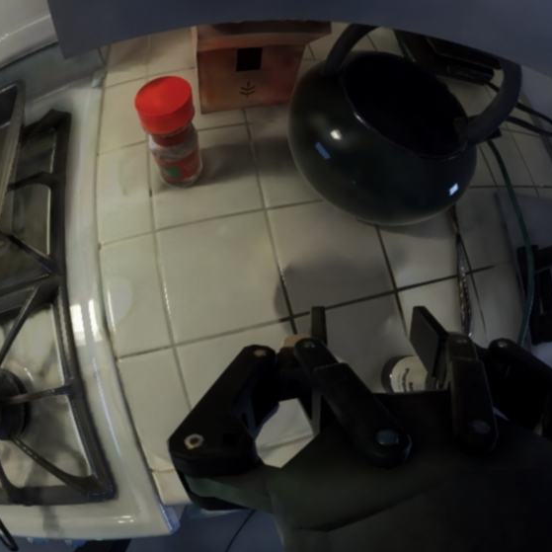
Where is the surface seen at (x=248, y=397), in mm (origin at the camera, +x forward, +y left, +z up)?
(98, 10, -39)

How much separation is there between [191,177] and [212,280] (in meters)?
0.104

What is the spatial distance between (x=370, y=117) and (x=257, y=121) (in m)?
0.139

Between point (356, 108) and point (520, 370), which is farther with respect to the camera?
point (356, 108)

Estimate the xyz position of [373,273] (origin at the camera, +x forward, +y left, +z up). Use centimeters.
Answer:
(31.2, -9.9, 0.4)

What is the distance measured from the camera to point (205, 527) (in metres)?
0.986

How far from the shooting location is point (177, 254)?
0.959 ft

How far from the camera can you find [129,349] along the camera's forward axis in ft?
0.881

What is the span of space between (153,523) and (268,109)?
46.4 cm

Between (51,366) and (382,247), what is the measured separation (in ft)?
1.270

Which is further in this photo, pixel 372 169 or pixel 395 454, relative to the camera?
pixel 372 169

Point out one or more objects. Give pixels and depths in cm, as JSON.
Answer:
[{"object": "burner grate", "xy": [76, 486], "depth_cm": 20.9}, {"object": "spice jar", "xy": [180, 166], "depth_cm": 26.7}, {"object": "dark kettle", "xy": [389, 156], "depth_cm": 23.2}]

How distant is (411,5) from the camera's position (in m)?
0.082

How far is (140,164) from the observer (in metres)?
0.307

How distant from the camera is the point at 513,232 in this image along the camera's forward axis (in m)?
0.343

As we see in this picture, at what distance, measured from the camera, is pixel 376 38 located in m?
0.404

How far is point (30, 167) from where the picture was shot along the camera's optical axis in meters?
0.333

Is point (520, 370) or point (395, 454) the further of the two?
point (520, 370)
